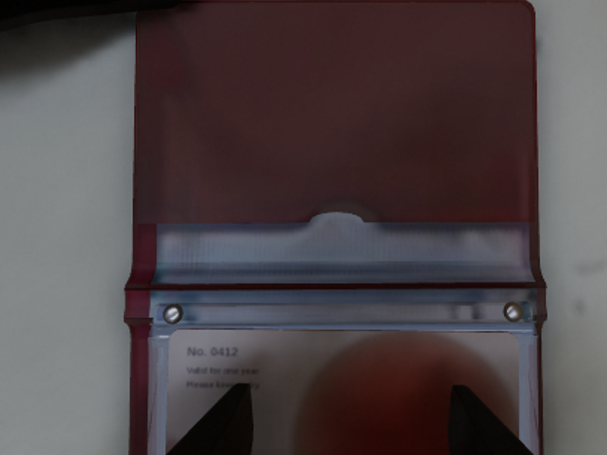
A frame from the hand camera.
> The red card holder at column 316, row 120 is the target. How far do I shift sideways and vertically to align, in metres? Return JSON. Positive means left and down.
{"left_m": 0.009, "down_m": -0.050}
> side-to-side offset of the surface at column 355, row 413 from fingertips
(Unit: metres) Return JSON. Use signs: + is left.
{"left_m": -0.001}
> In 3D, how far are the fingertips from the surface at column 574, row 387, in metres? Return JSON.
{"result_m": 0.067}
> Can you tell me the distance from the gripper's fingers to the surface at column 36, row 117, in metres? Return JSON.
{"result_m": 0.111}
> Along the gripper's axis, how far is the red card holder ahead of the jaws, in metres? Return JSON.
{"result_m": 0.046}
